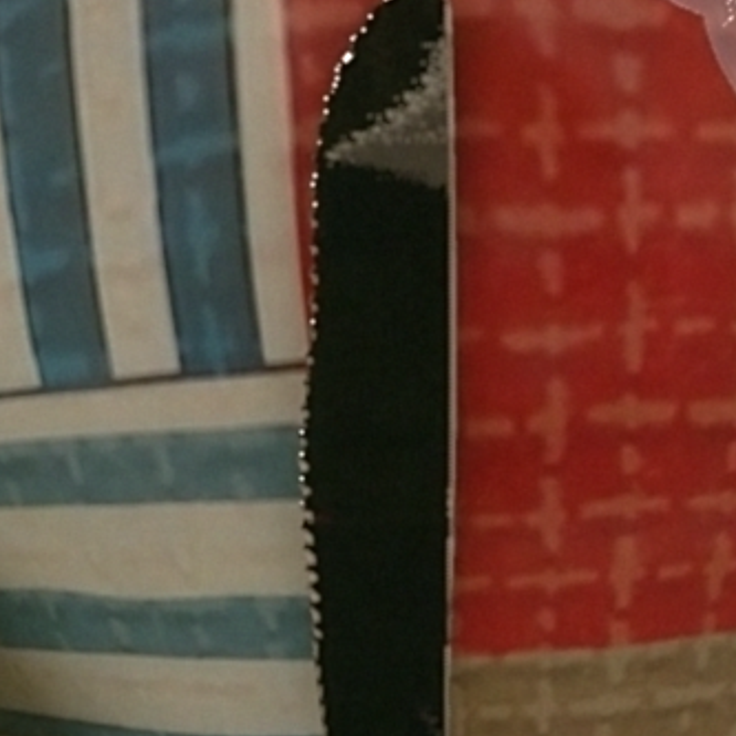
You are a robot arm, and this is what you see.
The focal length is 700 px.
| depth reading for the knife at [348, 409] | 3.2 inches |
| spatial distance pixel [74, 502] to pixel [697, 188] | 3.6 inches |
| pixel [679, 116] observed depth | 2.8 inches |
| lens-to-pixel [697, 188] distance | 2.9 inches |
| camera depth of pixel [398, 513] | 3.3 inches |
